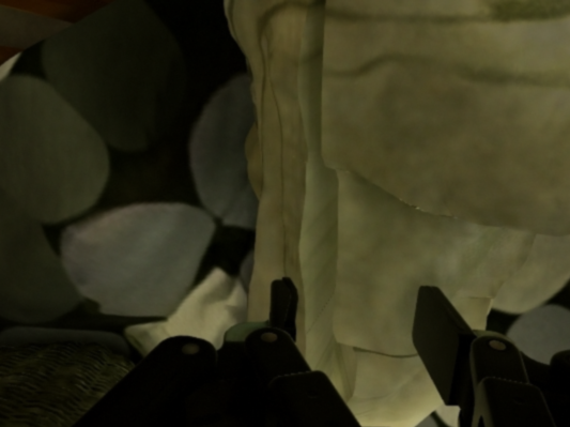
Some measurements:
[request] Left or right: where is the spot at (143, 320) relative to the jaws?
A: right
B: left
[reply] B
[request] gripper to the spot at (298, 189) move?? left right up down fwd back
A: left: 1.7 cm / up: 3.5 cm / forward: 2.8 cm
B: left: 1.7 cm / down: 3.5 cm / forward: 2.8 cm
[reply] A
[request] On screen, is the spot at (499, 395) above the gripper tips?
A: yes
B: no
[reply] B
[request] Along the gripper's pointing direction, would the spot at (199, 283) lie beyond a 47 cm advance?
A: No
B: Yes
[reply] A
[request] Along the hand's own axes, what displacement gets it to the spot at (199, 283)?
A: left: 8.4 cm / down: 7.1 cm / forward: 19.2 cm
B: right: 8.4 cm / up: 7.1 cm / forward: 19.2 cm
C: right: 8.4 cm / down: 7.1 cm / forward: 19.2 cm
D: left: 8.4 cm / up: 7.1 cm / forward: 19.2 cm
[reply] A
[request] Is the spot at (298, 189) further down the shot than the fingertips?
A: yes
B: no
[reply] B
